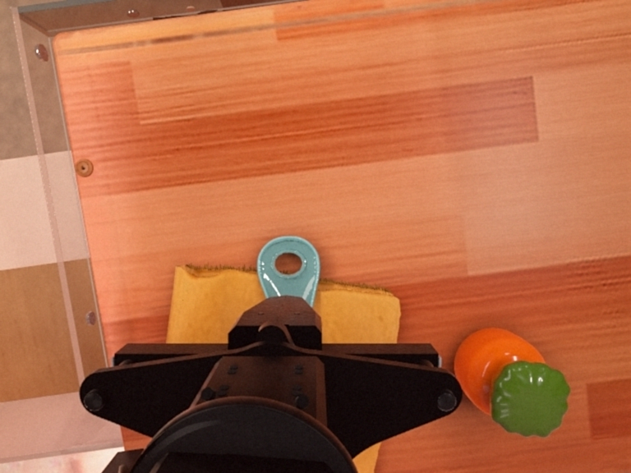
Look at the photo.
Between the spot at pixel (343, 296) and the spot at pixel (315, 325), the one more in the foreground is the spot at pixel (315, 325).
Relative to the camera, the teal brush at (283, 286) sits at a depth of 22.2 cm.
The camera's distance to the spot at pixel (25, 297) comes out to 43.9 cm.
